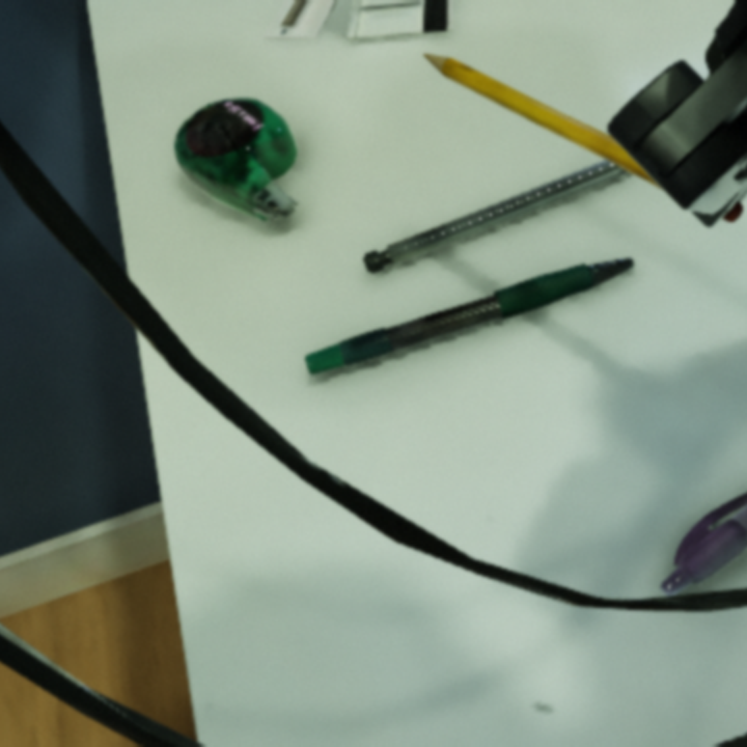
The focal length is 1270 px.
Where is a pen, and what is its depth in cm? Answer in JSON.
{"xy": [407, 247], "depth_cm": 51.8}
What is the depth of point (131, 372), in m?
1.18
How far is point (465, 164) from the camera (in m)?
0.56
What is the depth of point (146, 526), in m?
1.32
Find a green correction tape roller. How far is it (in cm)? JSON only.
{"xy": [241, 142], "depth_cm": 56.1}
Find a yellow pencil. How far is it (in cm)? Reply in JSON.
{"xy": [505, 94], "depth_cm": 43.9}
